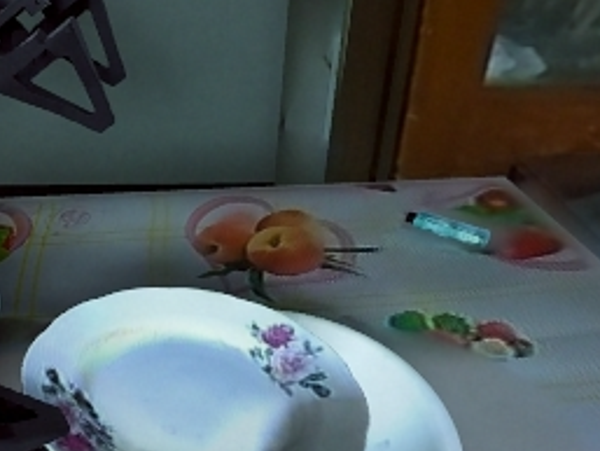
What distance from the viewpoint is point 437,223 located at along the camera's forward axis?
0.668 m

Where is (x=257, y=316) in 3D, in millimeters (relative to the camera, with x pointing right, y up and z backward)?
(-24, -51, -394)

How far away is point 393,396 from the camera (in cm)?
45.3

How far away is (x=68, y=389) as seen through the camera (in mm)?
309

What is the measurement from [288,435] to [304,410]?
1.7 centimetres

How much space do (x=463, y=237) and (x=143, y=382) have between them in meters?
0.393

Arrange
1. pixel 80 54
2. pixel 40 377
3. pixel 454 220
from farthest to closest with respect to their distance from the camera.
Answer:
pixel 454 220 → pixel 80 54 → pixel 40 377

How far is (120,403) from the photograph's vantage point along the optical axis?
323 mm

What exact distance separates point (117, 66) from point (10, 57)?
132 millimetres

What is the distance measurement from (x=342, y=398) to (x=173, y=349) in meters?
0.092

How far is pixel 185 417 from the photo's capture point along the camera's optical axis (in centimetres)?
32.6

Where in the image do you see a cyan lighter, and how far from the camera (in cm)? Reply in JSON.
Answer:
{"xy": [472, 232], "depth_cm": 66.0}

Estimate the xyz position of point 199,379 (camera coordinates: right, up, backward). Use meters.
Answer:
(-0.051, -0.079, -0.353)

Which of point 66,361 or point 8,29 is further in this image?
point 8,29

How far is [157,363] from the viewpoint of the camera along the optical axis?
357 mm

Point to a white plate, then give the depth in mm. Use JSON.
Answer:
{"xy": [197, 407], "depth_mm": 334}

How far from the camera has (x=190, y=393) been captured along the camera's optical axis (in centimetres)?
34.2

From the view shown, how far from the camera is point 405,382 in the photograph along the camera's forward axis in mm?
453

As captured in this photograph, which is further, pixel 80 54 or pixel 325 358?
pixel 80 54
